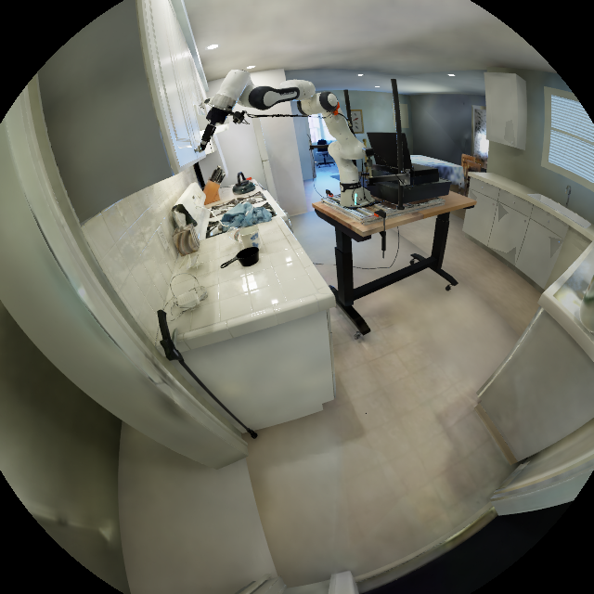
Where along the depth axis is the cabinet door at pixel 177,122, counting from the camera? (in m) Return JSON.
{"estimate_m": 0.455}
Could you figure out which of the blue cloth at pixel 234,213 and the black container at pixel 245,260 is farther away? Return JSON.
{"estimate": "blue cloth"}
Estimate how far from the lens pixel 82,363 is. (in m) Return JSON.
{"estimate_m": 0.429}
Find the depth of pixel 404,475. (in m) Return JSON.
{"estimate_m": 0.925}
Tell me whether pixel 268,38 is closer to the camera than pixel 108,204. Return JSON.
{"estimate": false}
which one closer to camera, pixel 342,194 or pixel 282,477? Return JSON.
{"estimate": "pixel 282,477"}
